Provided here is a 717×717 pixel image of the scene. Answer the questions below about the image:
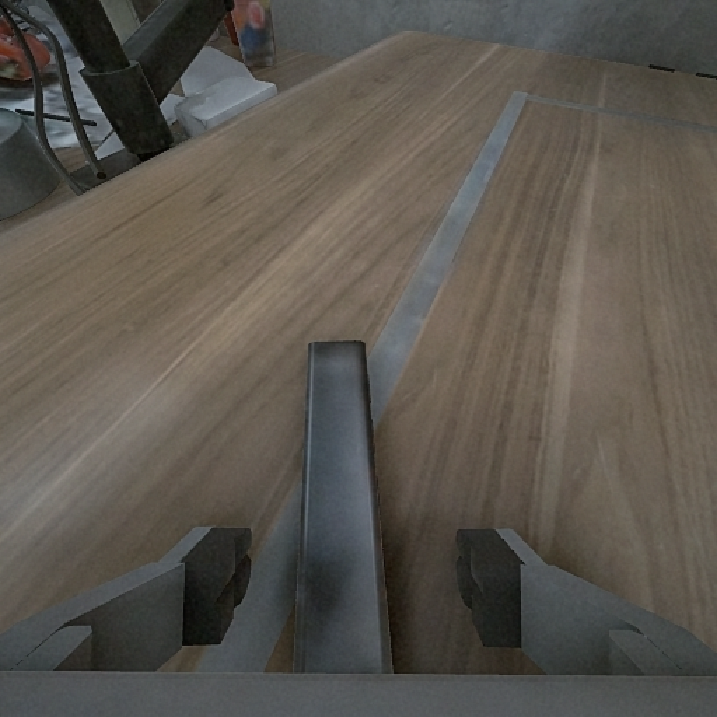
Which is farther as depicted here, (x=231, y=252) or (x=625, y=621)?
(x=231, y=252)

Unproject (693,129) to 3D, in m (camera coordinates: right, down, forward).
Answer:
(0.366, -0.250, 0.306)

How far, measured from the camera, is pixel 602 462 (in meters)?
0.117

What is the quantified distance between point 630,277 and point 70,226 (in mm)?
370

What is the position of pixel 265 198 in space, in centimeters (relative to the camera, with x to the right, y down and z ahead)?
(-7.1, -12.2, 21.3)

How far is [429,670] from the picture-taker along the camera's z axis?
8.4cm

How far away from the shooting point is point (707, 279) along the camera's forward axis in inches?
7.05

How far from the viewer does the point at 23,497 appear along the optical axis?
0.105 metres

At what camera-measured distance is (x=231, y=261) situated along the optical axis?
176 millimetres

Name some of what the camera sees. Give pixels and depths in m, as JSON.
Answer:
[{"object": "grey usb adapter", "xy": [339, 590], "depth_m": 0.084}]

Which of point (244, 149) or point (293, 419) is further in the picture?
point (244, 149)

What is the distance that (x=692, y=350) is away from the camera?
0.149m

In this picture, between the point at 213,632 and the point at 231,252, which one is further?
the point at 231,252

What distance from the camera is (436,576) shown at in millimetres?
96

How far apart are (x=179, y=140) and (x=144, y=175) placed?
150mm

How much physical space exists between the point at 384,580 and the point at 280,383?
86mm

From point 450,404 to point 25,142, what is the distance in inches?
18.53

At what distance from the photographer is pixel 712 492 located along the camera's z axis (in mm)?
112
